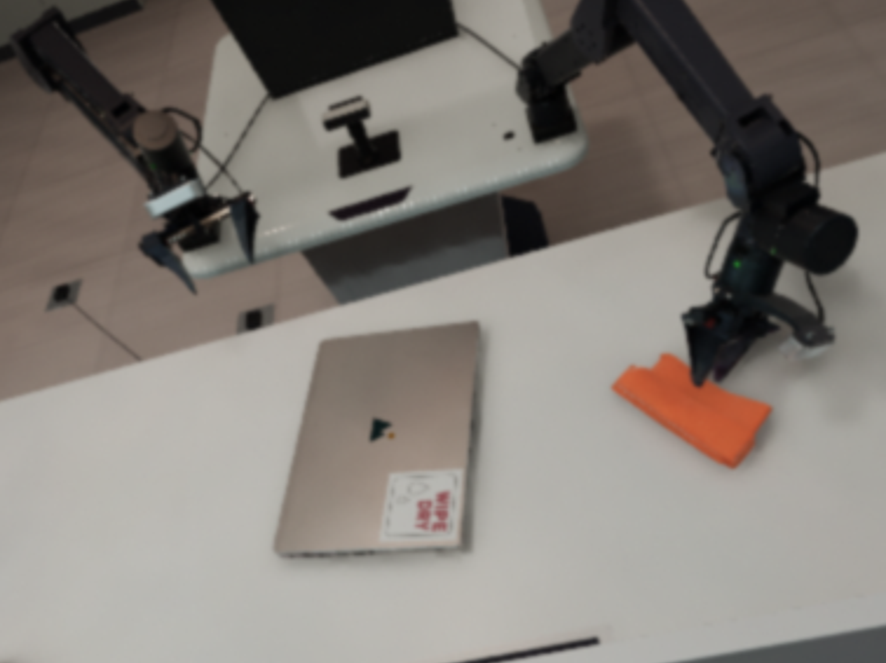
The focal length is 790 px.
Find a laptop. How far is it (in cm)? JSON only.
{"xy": [418, 436], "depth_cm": 94.5}
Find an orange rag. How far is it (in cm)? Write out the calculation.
Pixel: (716, 432)
Edge pixels: (626, 372), (754, 439)
Size in the image = √((754 - 626)² + (439 - 372)²) = 144 px
Actual size ≈ 15.4 cm
Depth = focal length · actual size / size in the image = 790 · 15.4 / 144 = 84.5 cm
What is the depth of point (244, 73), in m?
1.632
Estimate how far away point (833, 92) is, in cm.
217.9
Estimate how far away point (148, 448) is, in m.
1.099
